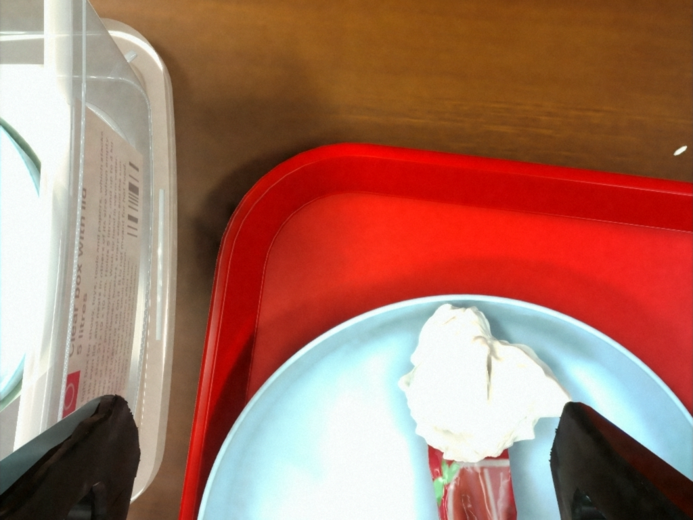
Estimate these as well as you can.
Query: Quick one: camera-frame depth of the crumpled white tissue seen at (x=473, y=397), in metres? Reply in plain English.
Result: From where the picture was taken, the crumpled white tissue seen at (x=473, y=397) is about 0.184m away.
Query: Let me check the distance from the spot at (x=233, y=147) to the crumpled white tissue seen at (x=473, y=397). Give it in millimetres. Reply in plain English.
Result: The spot at (x=233, y=147) and the crumpled white tissue seen at (x=473, y=397) are 133mm apart.
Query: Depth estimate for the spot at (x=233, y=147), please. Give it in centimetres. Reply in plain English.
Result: The camera sees the spot at (x=233, y=147) at a depth of 23.5cm.
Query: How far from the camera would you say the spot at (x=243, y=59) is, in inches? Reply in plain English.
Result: The camera is separated from the spot at (x=243, y=59) by 9.3in.
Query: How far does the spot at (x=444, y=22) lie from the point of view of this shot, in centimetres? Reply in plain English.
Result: The camera sees the spot at (x=444, y=22) at a depth of 23.7cm.
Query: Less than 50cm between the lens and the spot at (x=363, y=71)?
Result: yes
